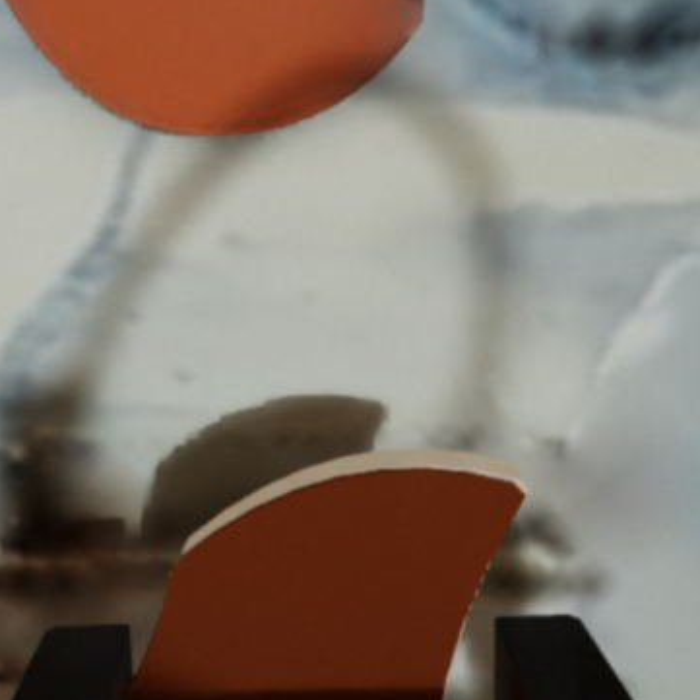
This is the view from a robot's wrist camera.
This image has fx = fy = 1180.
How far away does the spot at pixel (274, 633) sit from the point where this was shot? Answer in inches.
3.9 inches
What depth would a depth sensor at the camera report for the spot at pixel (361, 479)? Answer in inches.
3.7 inches
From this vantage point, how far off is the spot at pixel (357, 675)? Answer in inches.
3.9 inches
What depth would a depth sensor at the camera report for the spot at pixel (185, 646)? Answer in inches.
3.9 inches
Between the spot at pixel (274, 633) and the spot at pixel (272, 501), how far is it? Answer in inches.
0.5 inches
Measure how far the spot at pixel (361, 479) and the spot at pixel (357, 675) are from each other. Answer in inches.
0.7 inches
